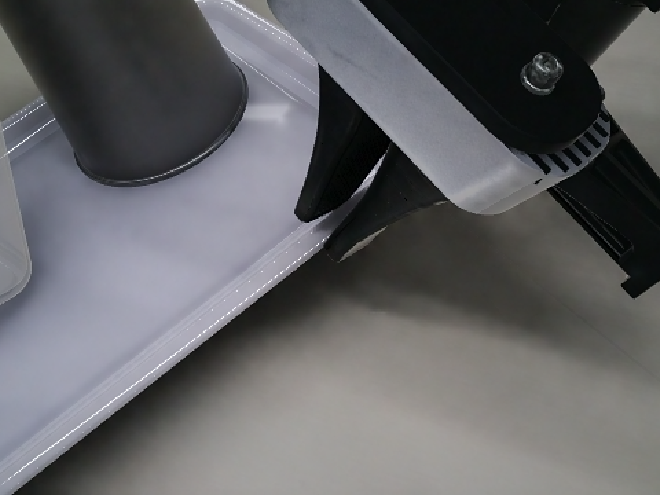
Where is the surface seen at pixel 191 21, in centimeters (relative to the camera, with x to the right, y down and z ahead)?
(-5.6, -9.2, 31.0)

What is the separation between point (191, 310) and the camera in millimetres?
279

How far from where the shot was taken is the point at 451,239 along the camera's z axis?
11.89 inches

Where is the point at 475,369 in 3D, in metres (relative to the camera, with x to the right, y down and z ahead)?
(0.052, 0.043, 0.272)

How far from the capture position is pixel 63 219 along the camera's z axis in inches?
13.06

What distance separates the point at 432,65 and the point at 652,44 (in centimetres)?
24.5

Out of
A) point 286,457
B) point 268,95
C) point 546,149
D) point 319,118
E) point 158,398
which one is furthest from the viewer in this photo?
point 268,95

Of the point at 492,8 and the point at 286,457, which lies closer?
the point at 492,8

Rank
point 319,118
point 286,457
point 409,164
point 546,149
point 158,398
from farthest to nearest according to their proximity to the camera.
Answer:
point 158,398, point 286,457, point 319,118, point 409,164, point 546,149

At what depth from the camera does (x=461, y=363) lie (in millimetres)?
274

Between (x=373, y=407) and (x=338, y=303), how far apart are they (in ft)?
0.15

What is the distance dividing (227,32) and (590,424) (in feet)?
0.83

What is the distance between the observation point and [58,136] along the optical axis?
0.37 m

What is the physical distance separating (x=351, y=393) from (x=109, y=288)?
0.10m

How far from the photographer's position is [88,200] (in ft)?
1.10

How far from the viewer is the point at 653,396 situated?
25.5 cm

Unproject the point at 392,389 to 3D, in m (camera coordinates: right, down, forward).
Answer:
(0.022, 0.051, 0.273)

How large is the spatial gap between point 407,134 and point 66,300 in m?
0.20

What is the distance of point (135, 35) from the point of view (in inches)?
11.35

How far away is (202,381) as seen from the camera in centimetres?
29.0

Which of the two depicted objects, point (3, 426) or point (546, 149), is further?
point (3, 426)

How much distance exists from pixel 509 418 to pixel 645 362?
50 millimetres

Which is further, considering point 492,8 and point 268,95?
point 268,95
